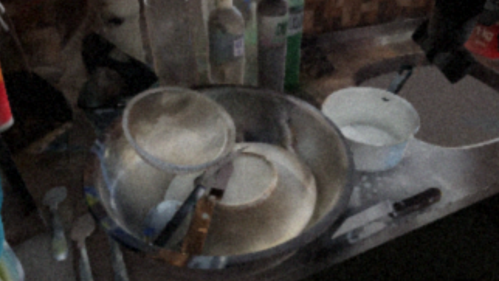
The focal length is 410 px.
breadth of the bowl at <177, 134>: 6.1 in.
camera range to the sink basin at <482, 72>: 41.3 in.
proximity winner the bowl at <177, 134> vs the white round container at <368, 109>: The bowl.
